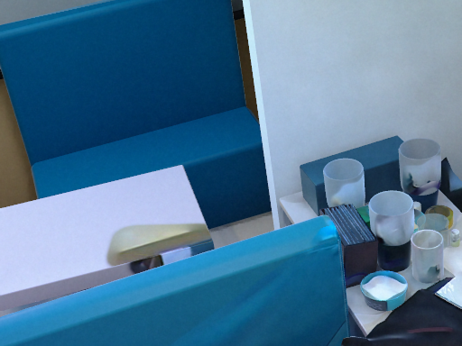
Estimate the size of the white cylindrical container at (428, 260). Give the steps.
True size: about 17.4 cm
Opposite edges: (427, 229), (427, 283)
Size in the image = 283 - 229 = 54 px
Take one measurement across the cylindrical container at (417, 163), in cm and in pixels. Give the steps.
True size: about 23.1 cm
Opposite edges: (420, 138), (420, 202)
Size in the image = 202 - 138 = 64 px
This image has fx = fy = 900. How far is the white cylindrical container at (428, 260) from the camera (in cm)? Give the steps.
Depth = focal length * true size / size in the image = 900 * 17.4 / 54 = 290.0 cm
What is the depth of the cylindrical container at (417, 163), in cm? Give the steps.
Depth = focal length * true size / size in the image = 900 * 23.1 / 64 = 324.8 cm
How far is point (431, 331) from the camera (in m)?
2.70
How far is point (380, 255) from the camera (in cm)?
297.8
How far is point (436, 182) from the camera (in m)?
3.17
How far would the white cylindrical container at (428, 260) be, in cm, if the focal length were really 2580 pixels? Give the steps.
Depth = focal length * true size / size in the image = 2580 * 17.4 / 54 = 831.3 cm
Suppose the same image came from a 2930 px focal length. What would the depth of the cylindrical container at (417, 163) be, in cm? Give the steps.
Depth = focal length * true size / size in the image = 2930 * 23.1 / 64 = 1057.5 cm
